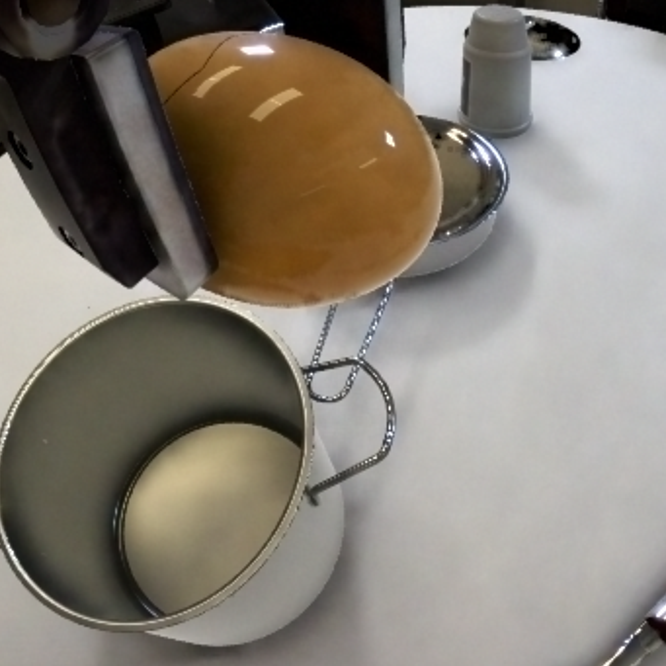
Question: Which is at a greater distance from the camera, the grey shaker bottle at 508,102 or the brown egg at 317,172? Answer in a sentence.
Answer: From the camera's viewpoint, the farther of the grey shaker bottle at 508,102 and the brown egg at 317,172 is the grey shaker bottle.

Question: how far between the silver pan at 463,241 and the tall silver pot at 165,424
Answer in a sentence.
Answer: Measured in 3D, the distance from the silver pan at 463,241 to the tall silver pot at 165,424 is 5.6 inches.

Question: In this picture, how far from the camera is the tall silver pot at 165,424? Answer in a sentence.
Answer: The distance from the camera to the tall silver pot at 165,424 comes out to 8.0 inches.

Question: Check whether the silver pan at 463,241 lies at a greater depth than the surface at 206,204.
Answer: yes

Question: Is the distance from the camera to the surface at 532,553 greater than the distance to the surface at 221,440?
Answer: no

